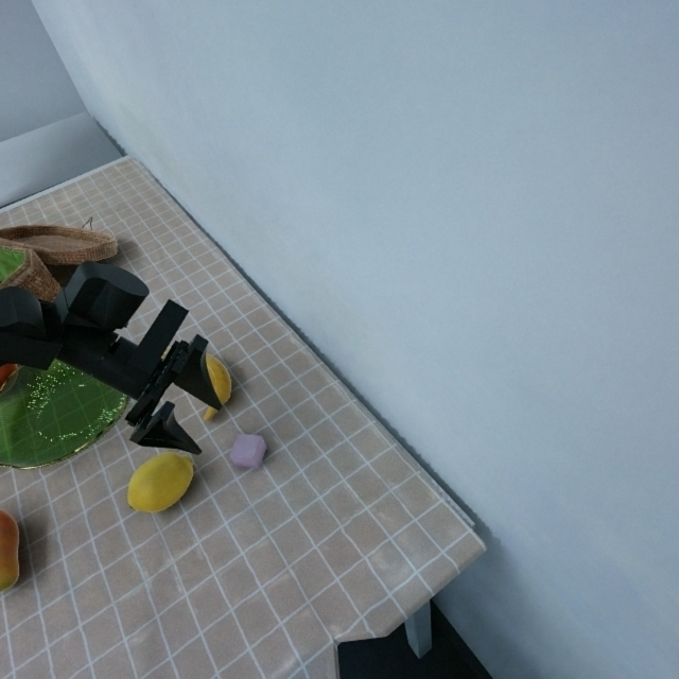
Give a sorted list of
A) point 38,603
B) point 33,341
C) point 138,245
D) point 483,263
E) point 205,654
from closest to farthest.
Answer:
point 483,263
point 33,341
point 205,654
point 38,603
point 138,245

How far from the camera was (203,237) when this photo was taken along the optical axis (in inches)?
42.85

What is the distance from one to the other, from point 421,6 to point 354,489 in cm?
52.4

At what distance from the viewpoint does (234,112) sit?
0.593 metres

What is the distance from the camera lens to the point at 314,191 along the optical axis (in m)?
0.517

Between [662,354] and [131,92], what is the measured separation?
1.130 meters

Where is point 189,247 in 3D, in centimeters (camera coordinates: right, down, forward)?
(-32.9, -20.1, 106.7)

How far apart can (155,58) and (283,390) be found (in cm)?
55.4

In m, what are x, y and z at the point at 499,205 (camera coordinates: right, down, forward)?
(0.099, -0.083, 0.301)

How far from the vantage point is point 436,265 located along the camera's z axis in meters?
0.394

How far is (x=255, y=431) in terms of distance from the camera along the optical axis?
716 mm

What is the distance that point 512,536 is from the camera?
0.547 m

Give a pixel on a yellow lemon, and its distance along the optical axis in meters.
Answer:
(150,481), 0.614 meters

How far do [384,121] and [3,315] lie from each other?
403mm

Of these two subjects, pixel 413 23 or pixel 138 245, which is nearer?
pixel 413 23

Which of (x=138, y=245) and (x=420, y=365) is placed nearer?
(x=420, y=365)

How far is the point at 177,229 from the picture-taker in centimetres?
112.5

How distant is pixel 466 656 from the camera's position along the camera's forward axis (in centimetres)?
107.5

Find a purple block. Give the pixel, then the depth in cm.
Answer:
(245, 456), 65.1 cm
